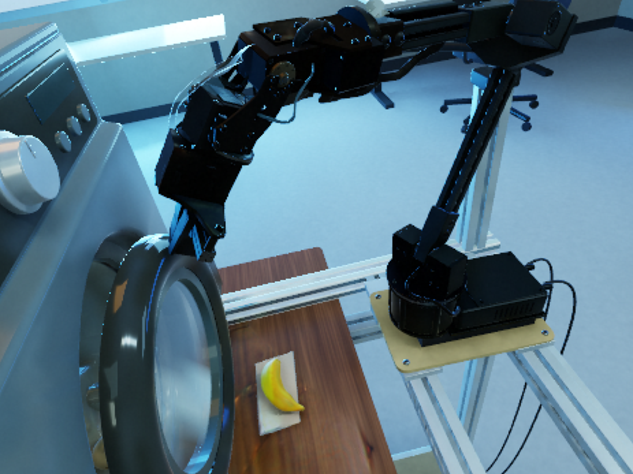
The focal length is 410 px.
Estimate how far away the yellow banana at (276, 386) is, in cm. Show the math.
Physical size ≈ 7.4 cm
Opposite edges: (265, 364), (290, 411)
Size in the image = √((290 - 265)² + (411 - 364)²) = 53 px
Distance = focal length × physical size / size in the image = 410 × 7.4 / 53 = 57.2 cm
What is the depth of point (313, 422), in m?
0.542
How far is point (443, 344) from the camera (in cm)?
54.3
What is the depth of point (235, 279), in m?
0.781
